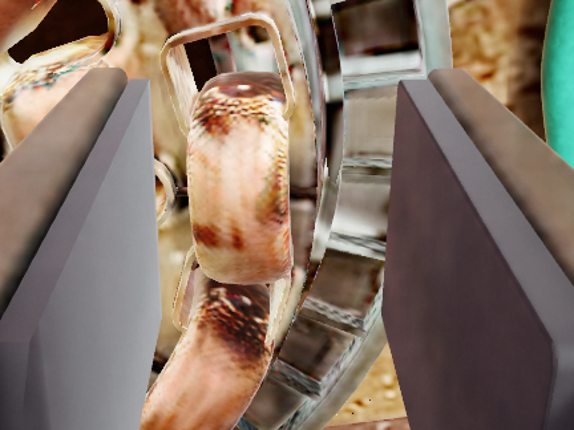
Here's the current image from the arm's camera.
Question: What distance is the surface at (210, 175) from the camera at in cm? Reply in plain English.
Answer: The z-distance from the camera to the surface at (210, 175) is 10.6 centimetres.

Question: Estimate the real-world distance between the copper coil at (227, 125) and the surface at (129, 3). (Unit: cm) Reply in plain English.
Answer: The copper coil at (227, 125) and the surface at (129, 3) are 1.9 centimetres apart.

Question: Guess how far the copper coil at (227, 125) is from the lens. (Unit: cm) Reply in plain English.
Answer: Measured from the camera, the copper coil at (227, 125) is 10.7 centimetres away.

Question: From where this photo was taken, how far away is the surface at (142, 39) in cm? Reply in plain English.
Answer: Seen from the camera, the surface at (142, 39) lies at a depth of 10.7 centimetres.

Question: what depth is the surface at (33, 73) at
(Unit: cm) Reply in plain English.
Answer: The depth of the surface at (33, 73) is 10.7 centimetres.

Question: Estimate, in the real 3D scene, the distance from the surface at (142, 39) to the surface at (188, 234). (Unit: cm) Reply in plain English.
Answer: The estimated distance from the surface at (188, 234) to the surface at (142, 39) is 2.7 centimetres.

